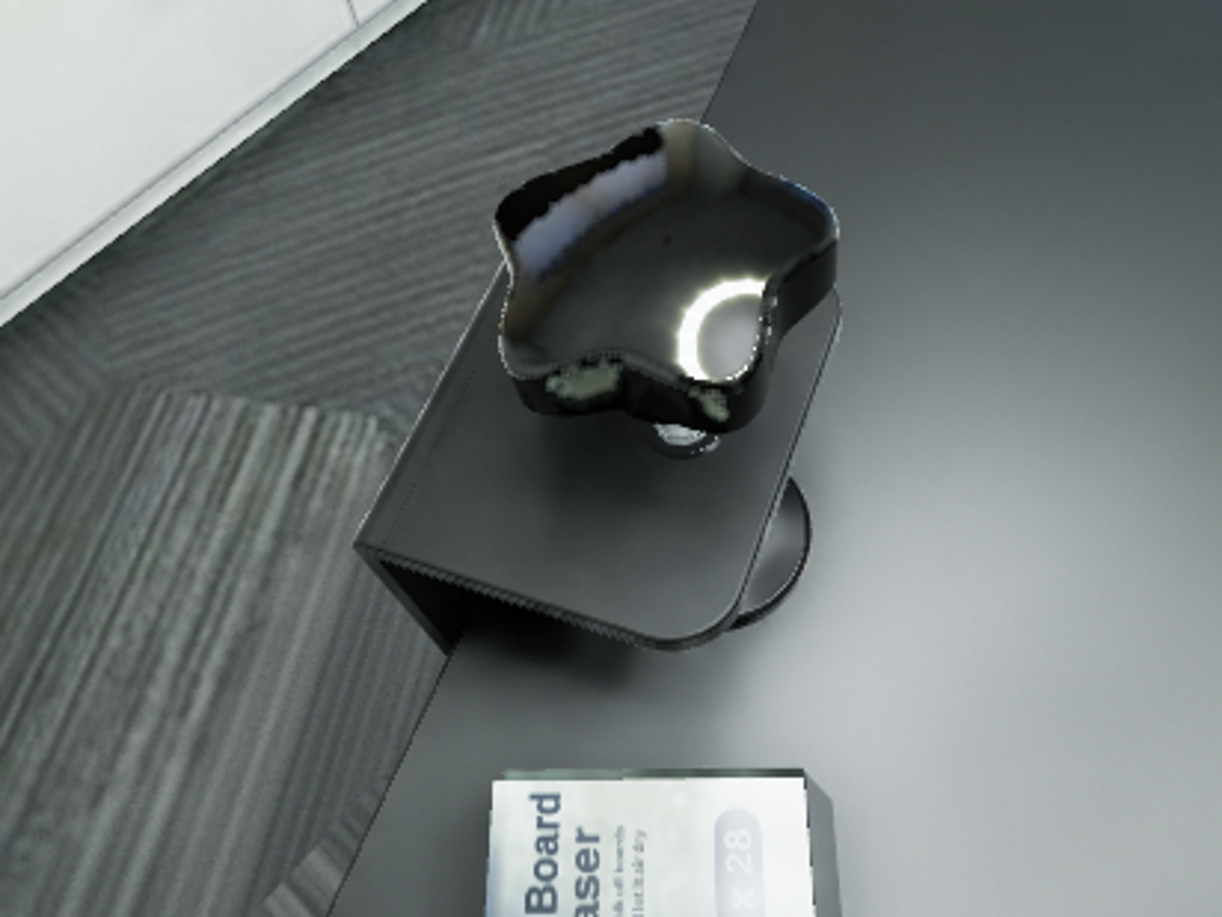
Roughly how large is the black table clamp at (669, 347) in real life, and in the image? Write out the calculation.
True size ≈ 7.4 cm
Endpoints: (552, 616), (750, 163)
Size in pixels = √((750 − 552)² + (616 − 163)²) = 494 px
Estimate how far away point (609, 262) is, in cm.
13.9
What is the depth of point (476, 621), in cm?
21.8
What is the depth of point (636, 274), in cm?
13.7
